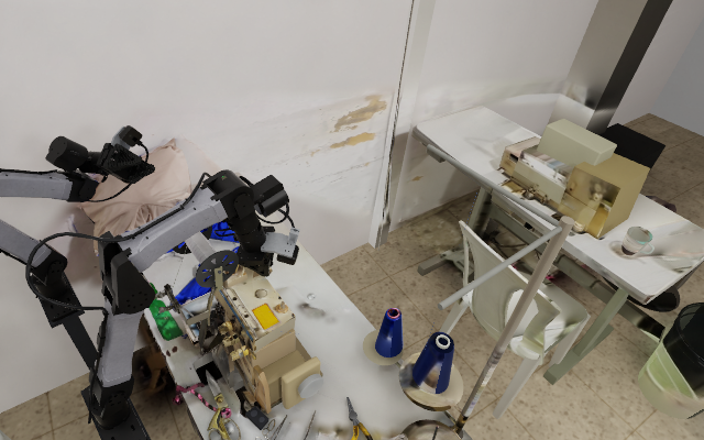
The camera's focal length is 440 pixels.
the tall blue thread cone at [436, 356]–the thread stand at [439, 403] distance (millimetres)	133
the spot at [62, 138] depth estimate (millimetres)	1049
camera range to the small blue thread cone at [391, 330] (millimetres)	1032
the tall blue thread cone at [436, 356] camera depth (millimetres)	908
